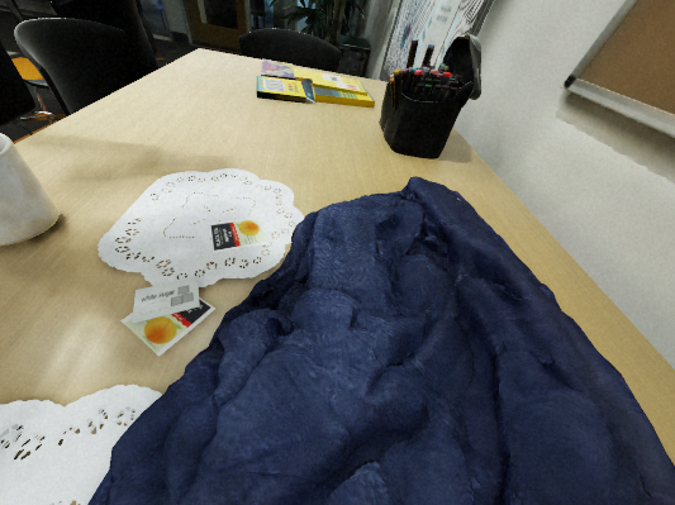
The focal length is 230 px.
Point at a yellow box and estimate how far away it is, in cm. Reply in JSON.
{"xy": [302, 87], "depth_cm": 72.4}
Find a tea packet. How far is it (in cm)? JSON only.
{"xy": [223, 239], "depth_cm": 30.1}
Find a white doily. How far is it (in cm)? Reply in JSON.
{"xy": [200, 247], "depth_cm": 28.9}
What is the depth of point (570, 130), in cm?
45.2
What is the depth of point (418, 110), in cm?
49.4
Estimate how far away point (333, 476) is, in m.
0.167
